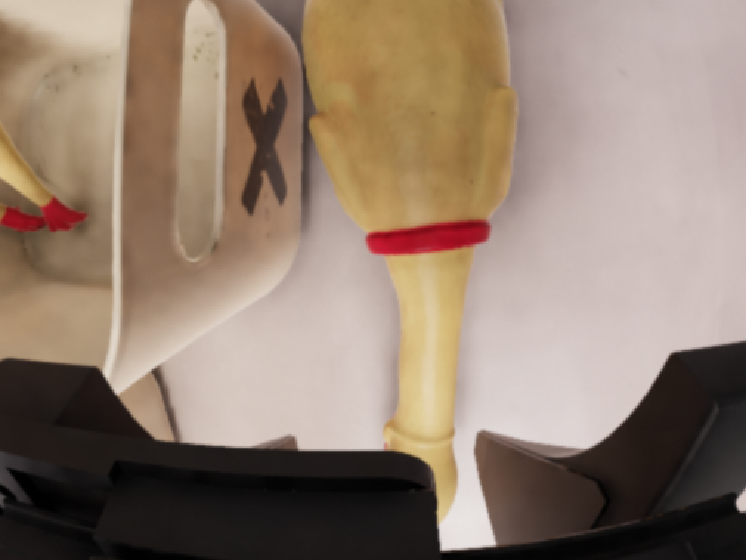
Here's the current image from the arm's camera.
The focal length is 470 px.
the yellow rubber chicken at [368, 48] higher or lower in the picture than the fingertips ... higher
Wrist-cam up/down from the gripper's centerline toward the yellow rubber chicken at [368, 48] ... up
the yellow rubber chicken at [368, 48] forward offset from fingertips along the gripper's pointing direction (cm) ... 5.5
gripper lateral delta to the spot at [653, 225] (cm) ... 13.1 to the right
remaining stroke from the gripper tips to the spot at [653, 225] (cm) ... 7.7
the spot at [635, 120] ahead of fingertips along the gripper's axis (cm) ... 9.6
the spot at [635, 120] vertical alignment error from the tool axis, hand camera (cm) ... 9.7 up
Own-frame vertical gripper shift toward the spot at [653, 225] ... up
